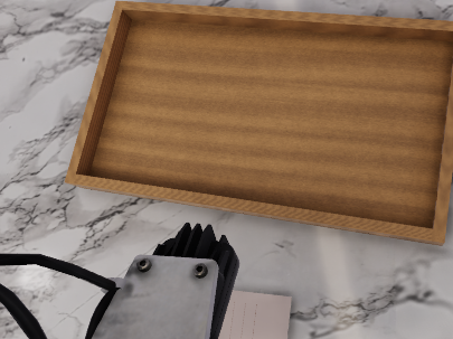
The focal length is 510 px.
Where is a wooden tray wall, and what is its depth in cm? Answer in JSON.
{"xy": [236, 207], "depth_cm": 36.7}
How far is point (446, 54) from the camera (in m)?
0.383
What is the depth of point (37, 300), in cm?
40.6
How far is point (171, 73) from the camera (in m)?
0.426
